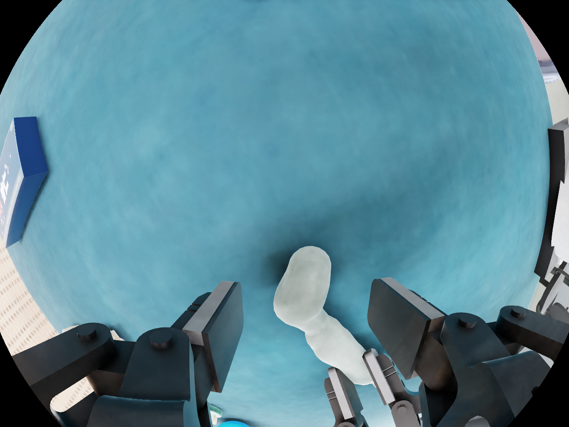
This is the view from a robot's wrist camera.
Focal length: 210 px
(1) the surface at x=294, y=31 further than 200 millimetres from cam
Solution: no
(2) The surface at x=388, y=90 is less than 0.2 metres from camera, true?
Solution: yes
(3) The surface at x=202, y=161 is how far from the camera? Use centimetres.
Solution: Roughly 9 centimetres.
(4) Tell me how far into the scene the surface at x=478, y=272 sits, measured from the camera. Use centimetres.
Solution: About 11 centimetres from the camera.
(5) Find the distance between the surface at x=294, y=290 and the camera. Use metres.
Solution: It's 0.08 metres away.
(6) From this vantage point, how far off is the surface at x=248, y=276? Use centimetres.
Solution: About 11 centimetres from the camera.
